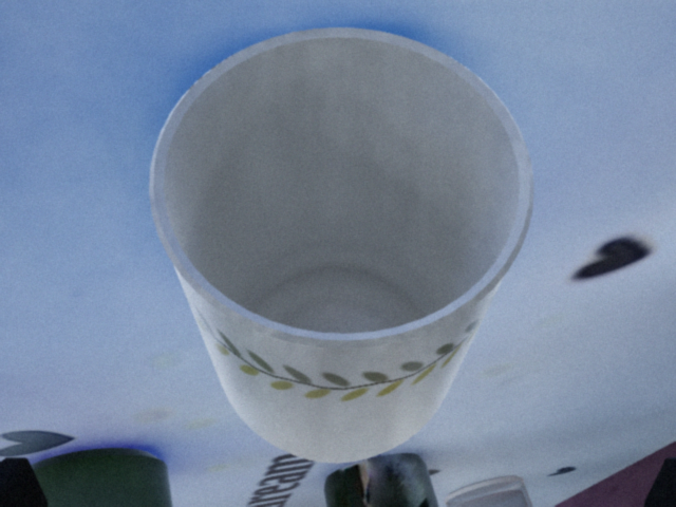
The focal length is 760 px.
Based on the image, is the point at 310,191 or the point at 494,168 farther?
the point at 310,191

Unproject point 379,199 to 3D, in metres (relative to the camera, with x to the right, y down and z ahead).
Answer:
(0.010, -0.013, 0.186)

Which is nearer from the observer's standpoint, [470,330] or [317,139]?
[470,330]

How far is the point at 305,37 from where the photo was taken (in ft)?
0.463

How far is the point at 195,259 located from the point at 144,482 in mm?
196

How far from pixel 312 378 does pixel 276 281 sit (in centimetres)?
8.6

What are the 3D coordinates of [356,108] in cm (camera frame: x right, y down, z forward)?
(0.4, -3.0, 15.9)

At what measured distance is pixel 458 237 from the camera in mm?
170

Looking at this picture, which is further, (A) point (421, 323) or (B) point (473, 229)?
(B) point (473, 229)

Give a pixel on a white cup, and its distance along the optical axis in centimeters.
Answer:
[390,206], 18.7 centimeters

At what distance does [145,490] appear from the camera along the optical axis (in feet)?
1.041

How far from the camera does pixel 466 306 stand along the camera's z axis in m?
0.115

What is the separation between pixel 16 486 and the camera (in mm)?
107

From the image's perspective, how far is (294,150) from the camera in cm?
16.9

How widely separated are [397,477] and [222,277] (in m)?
0.283

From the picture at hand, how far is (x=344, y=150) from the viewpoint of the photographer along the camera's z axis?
172mm

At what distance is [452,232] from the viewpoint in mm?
172

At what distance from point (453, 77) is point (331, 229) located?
0.235ft
